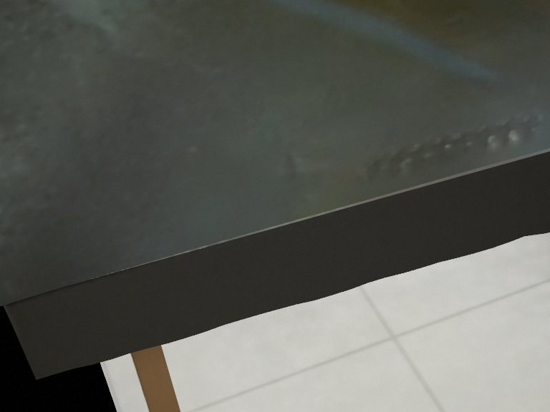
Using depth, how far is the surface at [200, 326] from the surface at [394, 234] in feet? about 0.9 ft
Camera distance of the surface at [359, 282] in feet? about 4.5 ft
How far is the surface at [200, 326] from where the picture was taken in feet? about 4.4 ft
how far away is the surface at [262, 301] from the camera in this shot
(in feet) about 4.4 ft
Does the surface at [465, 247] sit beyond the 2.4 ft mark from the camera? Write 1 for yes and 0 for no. 1
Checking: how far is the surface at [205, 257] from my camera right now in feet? about 4.2 ft
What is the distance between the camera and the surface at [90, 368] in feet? about 4.4 ft
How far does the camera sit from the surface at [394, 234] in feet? about 4.4 ft
